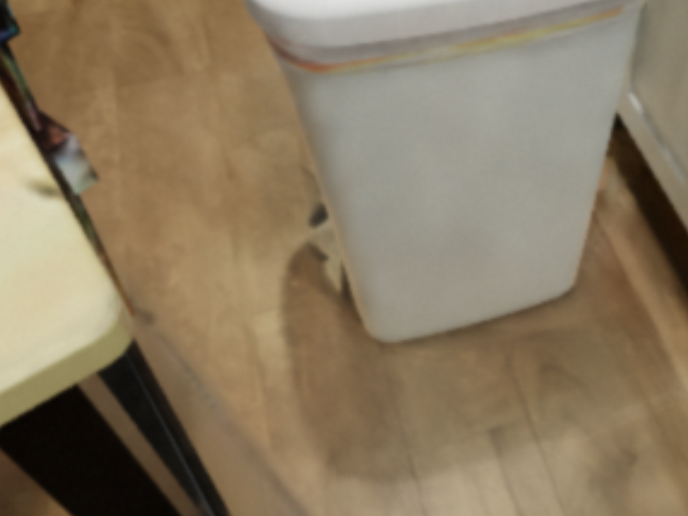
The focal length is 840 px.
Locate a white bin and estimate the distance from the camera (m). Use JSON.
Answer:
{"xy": [491, 186], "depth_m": 0.890}

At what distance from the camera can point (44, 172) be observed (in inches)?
14.72

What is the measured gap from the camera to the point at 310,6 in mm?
672

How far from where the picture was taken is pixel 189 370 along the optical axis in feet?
3.84

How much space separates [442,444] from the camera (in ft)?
3.44

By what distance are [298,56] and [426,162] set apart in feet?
0.61

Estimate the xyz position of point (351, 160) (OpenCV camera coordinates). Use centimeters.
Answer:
(1.1, -9.5, 82.5)

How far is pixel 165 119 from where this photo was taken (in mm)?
1452

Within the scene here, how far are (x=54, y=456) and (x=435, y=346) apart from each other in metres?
0.58

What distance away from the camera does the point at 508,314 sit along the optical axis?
44.80 inches

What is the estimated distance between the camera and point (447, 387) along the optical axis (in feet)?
3.58

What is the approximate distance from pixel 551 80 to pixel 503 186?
15.4 cm

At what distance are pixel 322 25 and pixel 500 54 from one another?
16.5cm

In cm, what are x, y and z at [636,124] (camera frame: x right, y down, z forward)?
(40.4, -18.6, 110.4)

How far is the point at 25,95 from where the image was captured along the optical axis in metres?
0.43
